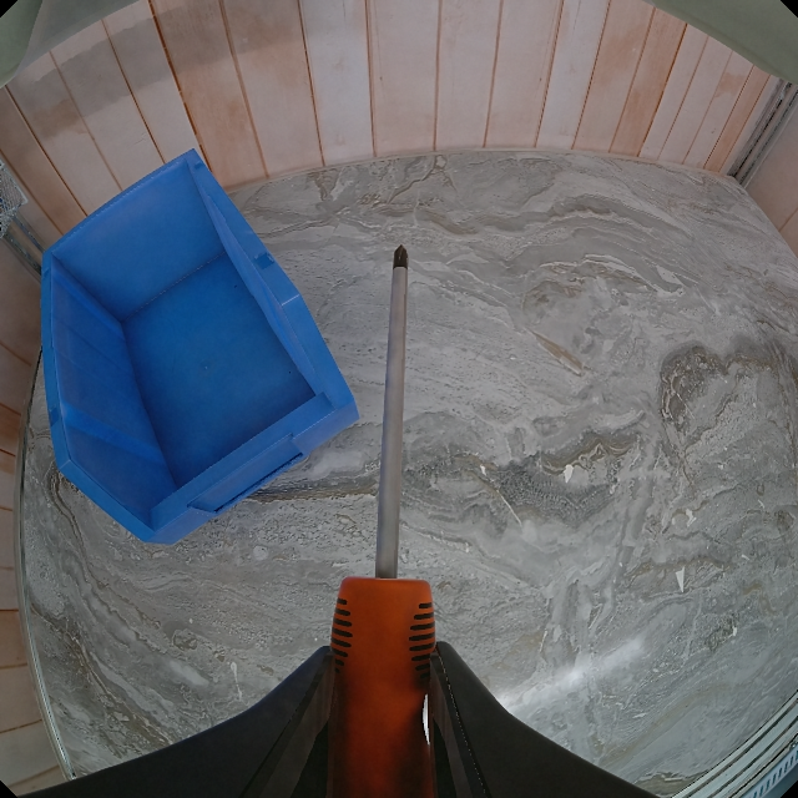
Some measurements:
the blue bin seen at (183, 382) left/right of gripper - Left
Image up/down needed from the gripper's centerline for the blue bin seen at (183, 382) - Up
the blue bin seen at (183, 382) distance along gripper axis - 0.20 metres
